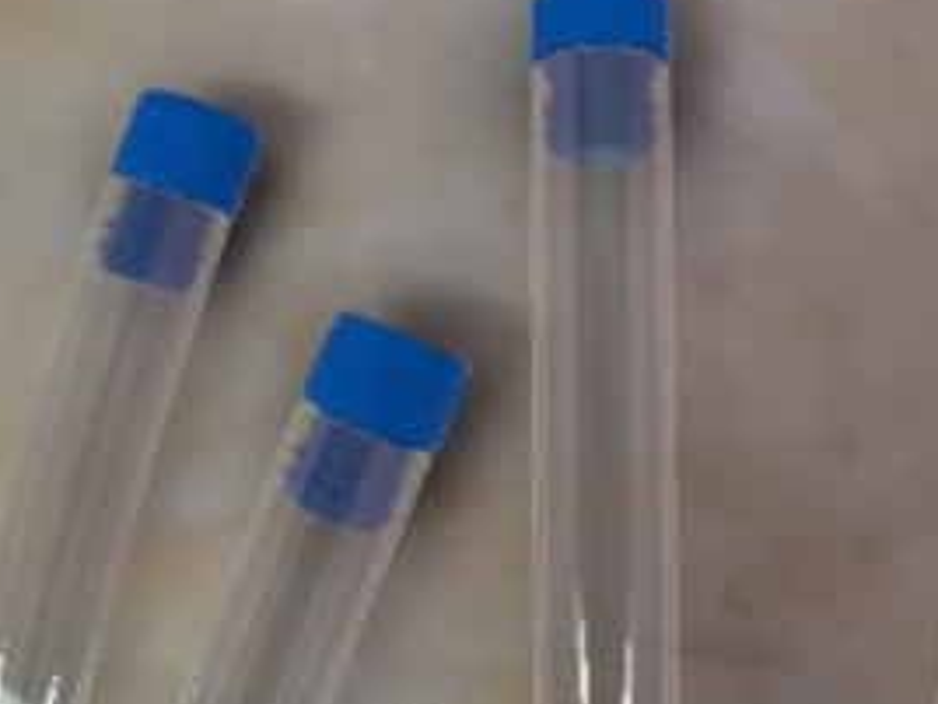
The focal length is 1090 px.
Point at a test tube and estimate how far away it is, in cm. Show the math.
Location: (586, 460)
Edge pixels: (535, 585), (674, 584)
Size in pixels = √((674 − 535)² + (585 − 584)²) = 139 px
True size ≈ 1.4 cm
Distance from the camera = focal length × true size ÷ size in pixels = 1090 × 1.4 ÷ 139 = 11.0 cm
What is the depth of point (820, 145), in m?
0.127
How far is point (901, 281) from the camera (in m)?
0.124
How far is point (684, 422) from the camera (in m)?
0.121
